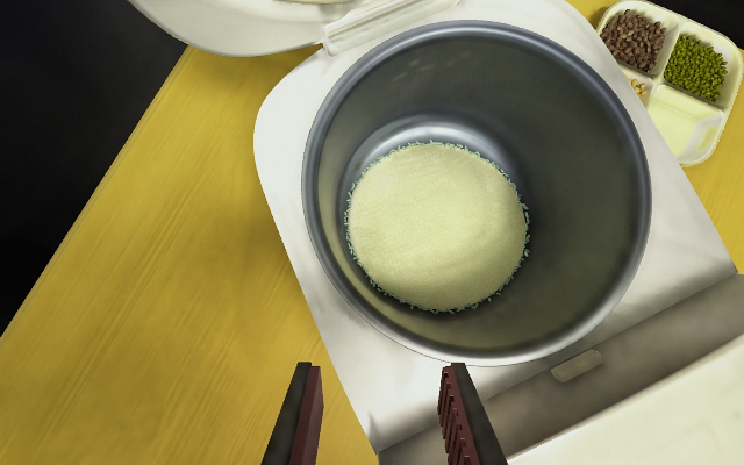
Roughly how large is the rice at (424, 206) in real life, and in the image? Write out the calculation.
Actual size ≈ 15.9 cm
Edge pixels: (390, 151), (483, 299)
Apparent size = √((483 - 390)² + (299 - 151)²) = 175 px
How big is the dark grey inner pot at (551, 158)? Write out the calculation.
Actual size ≈ 20.5 cm
Edge pixels: (301, 193), (652, 193)
Apparent size = 652 - 301 = 351 px
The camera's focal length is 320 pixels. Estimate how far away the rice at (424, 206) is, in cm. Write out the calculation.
Depth = focal length × actual size / apparent size = 320 × 15.9 / 175 = 29.1 cm
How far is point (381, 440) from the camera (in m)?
0.177
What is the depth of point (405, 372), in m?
0.181
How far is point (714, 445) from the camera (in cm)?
14.0
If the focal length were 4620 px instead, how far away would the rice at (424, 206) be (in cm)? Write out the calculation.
Depth = focal length × actual size / apparent size = 4620 × 15.9 / 175 = 419.8 cm
